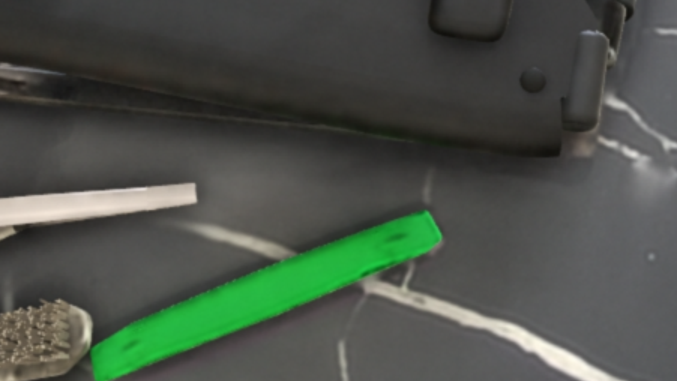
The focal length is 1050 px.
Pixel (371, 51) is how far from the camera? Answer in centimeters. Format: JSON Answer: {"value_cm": 23.6}
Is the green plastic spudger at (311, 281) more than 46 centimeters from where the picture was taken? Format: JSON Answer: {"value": false}
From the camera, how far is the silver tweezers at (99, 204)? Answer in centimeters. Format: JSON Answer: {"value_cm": 25.7}
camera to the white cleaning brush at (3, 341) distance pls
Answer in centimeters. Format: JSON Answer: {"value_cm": 23.9}
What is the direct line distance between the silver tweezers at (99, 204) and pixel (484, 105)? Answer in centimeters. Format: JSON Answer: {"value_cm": 9.6}
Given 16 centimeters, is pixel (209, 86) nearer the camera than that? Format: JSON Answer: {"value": false}
